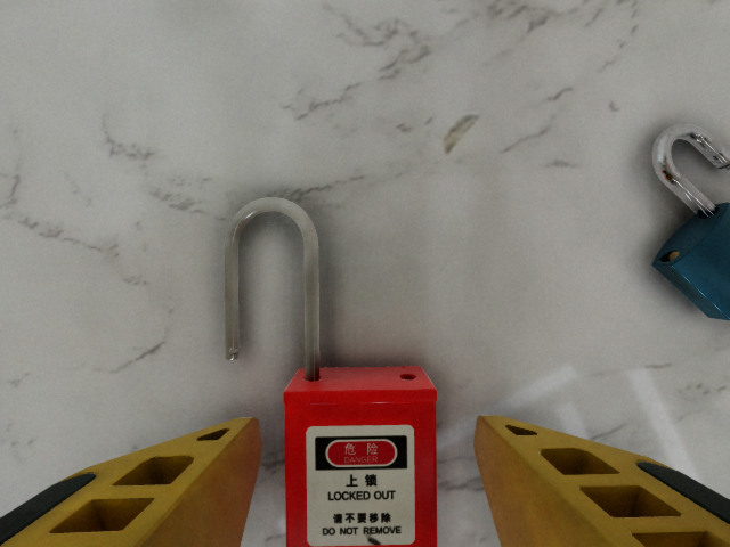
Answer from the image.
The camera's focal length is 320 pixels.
**The small blue padlock at pixel x=692, y=275 — how far ahead of the fingertips along the approach axis?**
1.0cm

**In the end effector's frame, what displacement reaches the spot at pixel x=491, y=76?**
right by 3.9cm, up by 9.8cm and forward by 3.8cm

**how far sideways is the small blue padlock at pixel x=692, y=275 from the tool tip**
right by 9.2cm

**Give the vertical distance between the gripper's pointing direction and the small blue padlock at pixel x=692, y=275 in the hand-mounted camera view.**
up by 4.2cm

**So is the spot at pixel x=721, y=13 left of the fingers, or right of them?**
right

**tool tip to the spot at pixel x=689, y=149, distance please**
13.1cm

**how much further does the gripper need to advance to be level with the spot at pixel x=721, y=13**
4.5cm

